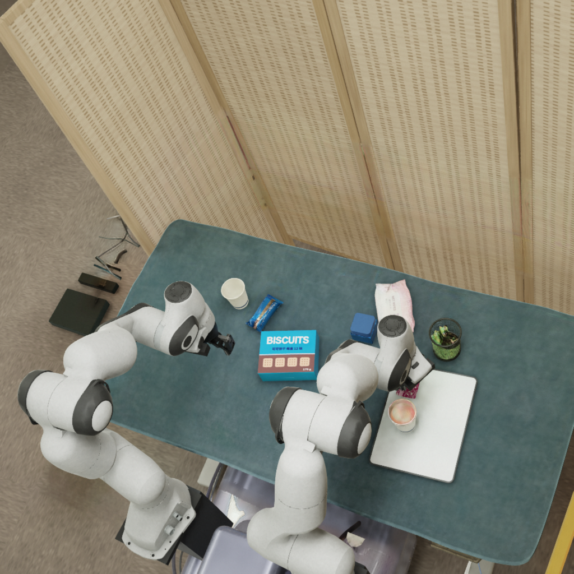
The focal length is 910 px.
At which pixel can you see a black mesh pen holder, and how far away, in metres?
(434,353), 2.540 metres

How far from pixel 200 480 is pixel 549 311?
4.683ft

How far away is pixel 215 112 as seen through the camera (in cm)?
292.1

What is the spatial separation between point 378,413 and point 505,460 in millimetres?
361

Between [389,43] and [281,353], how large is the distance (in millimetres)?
902

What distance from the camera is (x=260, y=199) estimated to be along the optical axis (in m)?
3.377

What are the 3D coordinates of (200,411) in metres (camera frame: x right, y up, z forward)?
(-0.250, -0.359, 2.628)

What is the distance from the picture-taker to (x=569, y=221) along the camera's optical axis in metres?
2.618

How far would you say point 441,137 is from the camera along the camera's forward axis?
8.398 ft

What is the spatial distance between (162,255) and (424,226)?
2.868 ft

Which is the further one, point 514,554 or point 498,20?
point 514,554

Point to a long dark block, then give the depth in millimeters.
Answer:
(101, 285), 3805 millimeters

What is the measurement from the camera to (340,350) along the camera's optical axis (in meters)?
2.181

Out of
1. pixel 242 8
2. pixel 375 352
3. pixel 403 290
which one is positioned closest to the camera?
pixel 375 352

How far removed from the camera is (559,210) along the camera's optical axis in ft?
8.531

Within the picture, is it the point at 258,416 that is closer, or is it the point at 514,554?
the point at 514,554

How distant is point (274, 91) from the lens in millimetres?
2726

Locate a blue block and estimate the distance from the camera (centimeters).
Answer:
[359, 332], 257.0 centimeters

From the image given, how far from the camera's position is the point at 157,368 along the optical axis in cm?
273.0

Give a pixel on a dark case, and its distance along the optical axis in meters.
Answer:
[86,318], 3.727 meters

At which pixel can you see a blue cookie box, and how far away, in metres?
[300, 346], 2.597 metres

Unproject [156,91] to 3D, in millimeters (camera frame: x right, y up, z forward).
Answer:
(-380, 571, 2654)
